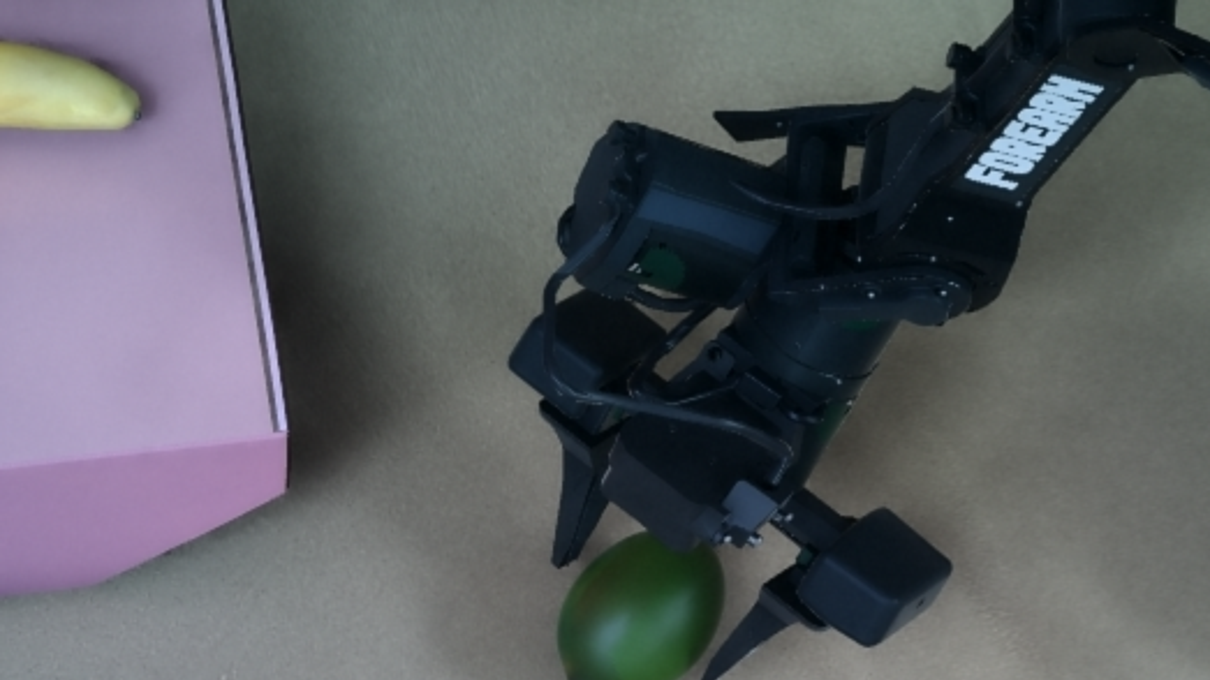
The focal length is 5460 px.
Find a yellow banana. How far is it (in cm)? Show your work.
Pixel: (42, 82)
Endpoints: (70, 55), (70, 128)
Span in pixels = 128 - 55 = 73 px
Actual span ≈ 2.8 cm
Depth = focal length · actual span / span in pixels = 5460 · 2.8 / 73 = 209.4 cm
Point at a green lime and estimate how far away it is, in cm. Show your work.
Pixel: (642, 639)
Endpoints: (562, 605), (717, 631)
Span in pixels = √((717 - 562)² + (631 - 605)²) = 157 px
Actual span ≈ 6.2 cm
Depth = focal length · actual span / span in pixels = 5460 · 6.2 / 157 = 215.6 cm
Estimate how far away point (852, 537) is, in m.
2.10
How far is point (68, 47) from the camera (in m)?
2.15
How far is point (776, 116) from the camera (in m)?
2.05
